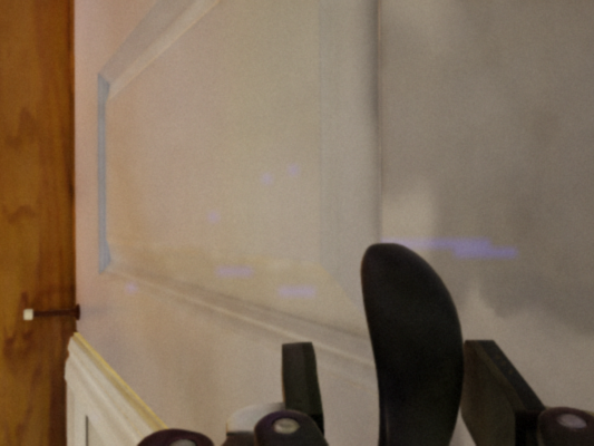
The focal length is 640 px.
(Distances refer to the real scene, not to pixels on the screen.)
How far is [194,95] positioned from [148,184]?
14.4 centimetres

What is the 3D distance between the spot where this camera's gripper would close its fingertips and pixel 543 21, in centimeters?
10.6

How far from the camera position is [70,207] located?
3.262 ft

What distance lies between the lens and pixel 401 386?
0.145 metres

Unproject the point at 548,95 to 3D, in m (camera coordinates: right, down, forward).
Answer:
(0.069, -0.035, 0.177)

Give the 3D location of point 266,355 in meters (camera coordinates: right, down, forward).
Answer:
(-0.016, 0.071, 0.345)

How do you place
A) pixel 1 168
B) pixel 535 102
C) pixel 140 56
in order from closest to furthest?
pixel 535 102
pixel 140 56
pixel 1 168

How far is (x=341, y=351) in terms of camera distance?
0.943 feet

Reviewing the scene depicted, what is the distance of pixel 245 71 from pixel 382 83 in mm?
141

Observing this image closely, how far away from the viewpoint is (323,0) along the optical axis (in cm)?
28.9

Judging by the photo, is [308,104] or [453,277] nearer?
[453,277]

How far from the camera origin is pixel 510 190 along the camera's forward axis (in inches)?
7.47

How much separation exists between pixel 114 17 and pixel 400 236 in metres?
0.574

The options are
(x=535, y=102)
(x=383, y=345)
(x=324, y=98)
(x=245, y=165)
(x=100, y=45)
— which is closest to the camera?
(x=383, y=345)

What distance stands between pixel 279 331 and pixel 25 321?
74.5 cm

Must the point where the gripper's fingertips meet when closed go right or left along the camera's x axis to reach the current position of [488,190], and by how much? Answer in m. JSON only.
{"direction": "right", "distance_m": 0.036}

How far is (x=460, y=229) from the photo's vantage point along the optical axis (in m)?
0.209

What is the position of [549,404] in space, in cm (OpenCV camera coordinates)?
(6.9, 5.0, 17.8)

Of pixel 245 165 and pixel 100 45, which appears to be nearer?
pixel 245 165

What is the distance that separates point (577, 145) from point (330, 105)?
13.6 cm

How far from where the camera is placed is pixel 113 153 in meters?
0.715

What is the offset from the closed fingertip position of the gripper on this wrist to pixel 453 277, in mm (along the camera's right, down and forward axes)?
(28, -22, 49)

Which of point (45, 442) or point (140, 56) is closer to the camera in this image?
point (140, 56)

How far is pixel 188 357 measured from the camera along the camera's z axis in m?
0.469

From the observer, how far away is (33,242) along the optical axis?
0.970 metres

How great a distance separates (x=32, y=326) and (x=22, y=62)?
40.0 cm

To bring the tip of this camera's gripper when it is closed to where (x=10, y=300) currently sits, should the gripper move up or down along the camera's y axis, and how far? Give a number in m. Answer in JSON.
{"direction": "down", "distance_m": 0.077}
